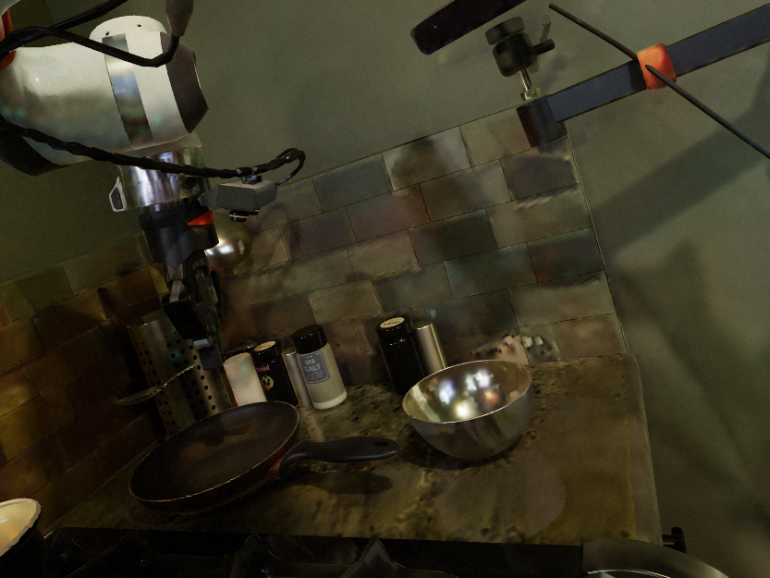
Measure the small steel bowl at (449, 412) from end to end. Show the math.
Physical span ≈ 10.8 cm
Edges: (411, 423), (532, 398)
Span in the image = sqrt((532 - 411)^2 + (423 - 398)^2) = 124 px
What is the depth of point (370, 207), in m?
0.720
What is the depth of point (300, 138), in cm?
74.8
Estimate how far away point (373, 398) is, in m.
0.735
